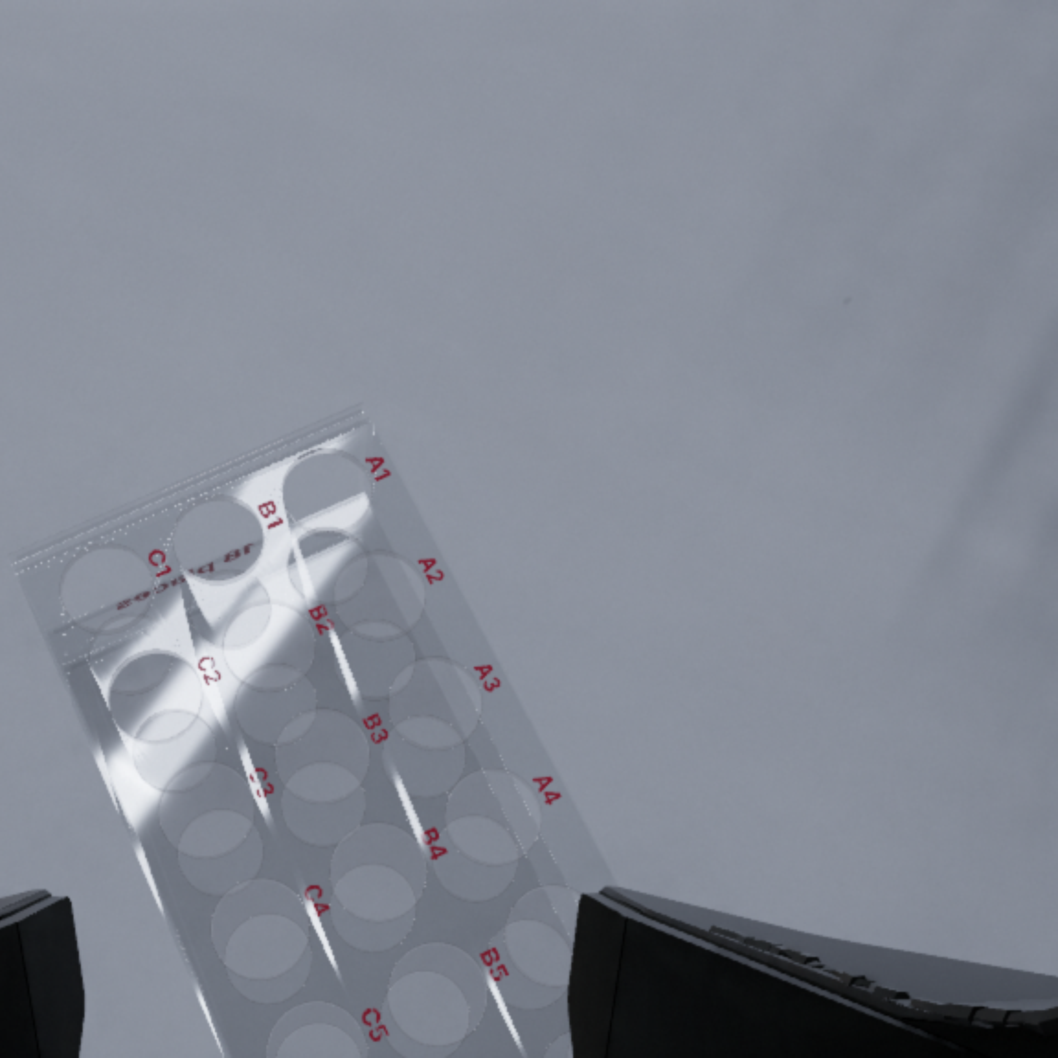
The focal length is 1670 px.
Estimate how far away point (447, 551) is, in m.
0.404
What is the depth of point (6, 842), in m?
0.377
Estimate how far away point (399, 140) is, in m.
0.446
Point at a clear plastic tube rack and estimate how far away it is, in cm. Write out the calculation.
Pixel: (393, 796)
Edge pixels: (143, 868), (525, 703)
Apparent size = sqrt((525 - 143)**2 + (868 - 703)**2) = 416 px
Physical size ~ 7.7 cm
Depth = focal length * physical size / apparent size = 1670 * 7.7 / 416 = 30.9 cm
